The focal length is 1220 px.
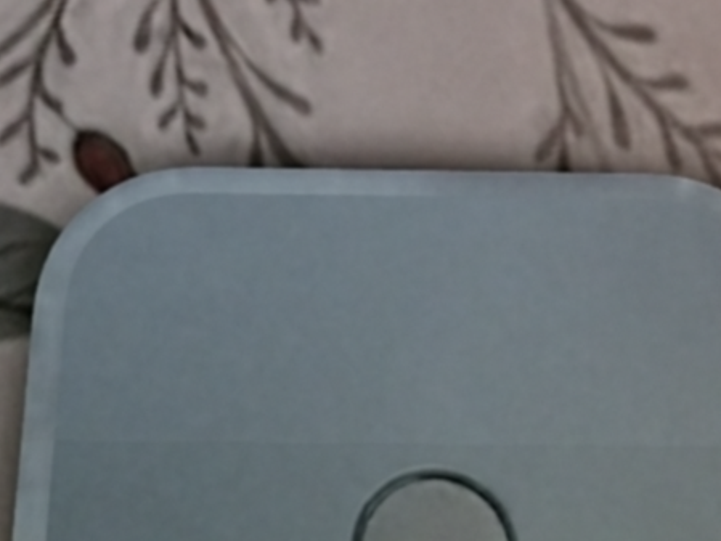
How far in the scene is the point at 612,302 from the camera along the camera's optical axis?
0.117m

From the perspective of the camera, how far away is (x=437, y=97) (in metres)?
0.136

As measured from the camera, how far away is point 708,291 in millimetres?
118

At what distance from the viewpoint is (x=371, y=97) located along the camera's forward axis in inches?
5.32

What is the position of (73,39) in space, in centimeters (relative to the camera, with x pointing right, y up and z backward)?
(-3.2, 2.6, -13.5)

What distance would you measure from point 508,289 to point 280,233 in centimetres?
2.2

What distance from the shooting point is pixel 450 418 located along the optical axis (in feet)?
0.373

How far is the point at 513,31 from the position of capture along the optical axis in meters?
0.138

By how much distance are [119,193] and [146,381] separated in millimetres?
19

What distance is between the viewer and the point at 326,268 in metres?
0.116

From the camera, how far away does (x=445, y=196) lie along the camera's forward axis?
11.9 cm

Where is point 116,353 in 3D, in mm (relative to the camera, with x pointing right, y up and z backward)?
(-23, -8, -113)

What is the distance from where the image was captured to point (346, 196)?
0.118 m

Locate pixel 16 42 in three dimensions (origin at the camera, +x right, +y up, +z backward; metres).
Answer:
(-0.039, 0.026, -0.134)
